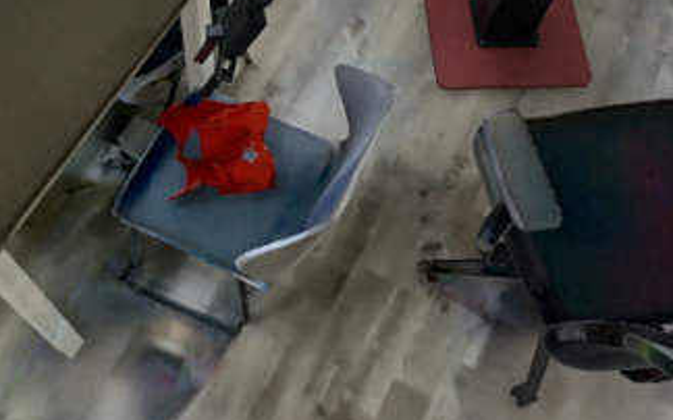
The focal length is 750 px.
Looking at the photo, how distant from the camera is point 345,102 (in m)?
1.62

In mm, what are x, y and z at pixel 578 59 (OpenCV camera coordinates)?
(735, -468, 2388)

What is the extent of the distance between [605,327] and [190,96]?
1019 millimetres

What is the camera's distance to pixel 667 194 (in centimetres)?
170.8

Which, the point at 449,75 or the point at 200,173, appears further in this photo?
the point at 449,75

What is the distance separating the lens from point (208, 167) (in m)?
1.59

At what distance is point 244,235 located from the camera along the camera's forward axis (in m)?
1.64

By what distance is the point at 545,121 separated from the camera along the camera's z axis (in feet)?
5.75

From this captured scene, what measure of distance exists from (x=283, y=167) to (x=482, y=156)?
44.7 centimetres

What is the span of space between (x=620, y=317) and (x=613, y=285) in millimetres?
64

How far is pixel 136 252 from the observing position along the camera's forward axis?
1.88m

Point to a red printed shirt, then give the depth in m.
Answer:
[235,163], 1.594 m

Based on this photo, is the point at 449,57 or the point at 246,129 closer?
the point at 246,129

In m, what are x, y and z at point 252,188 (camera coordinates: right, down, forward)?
(-0.184, -0.048, 1.603)

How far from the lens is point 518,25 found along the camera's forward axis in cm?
231.2

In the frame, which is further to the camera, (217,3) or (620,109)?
(217,3)

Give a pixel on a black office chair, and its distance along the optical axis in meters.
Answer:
(609, 217), 1.672 meters

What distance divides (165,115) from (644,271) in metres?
1.06

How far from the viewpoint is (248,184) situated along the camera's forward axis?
158.2 centimetres
